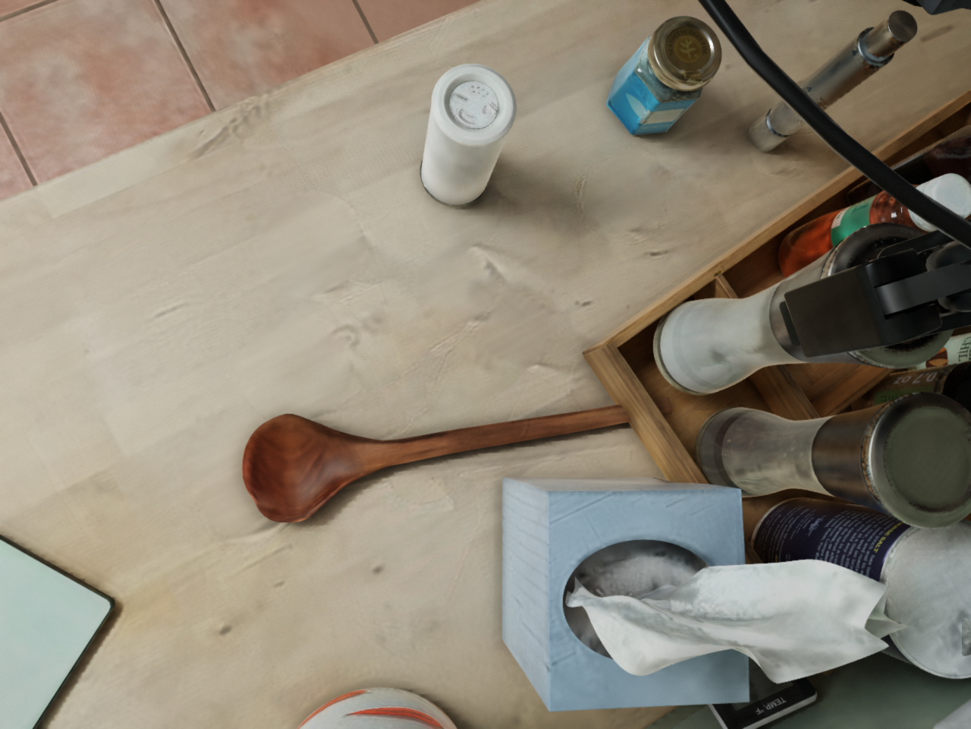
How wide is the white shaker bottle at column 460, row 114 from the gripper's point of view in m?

0.050

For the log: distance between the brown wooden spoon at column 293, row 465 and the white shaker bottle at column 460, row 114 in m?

0.252

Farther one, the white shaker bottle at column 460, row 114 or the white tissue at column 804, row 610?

white shaker bottle

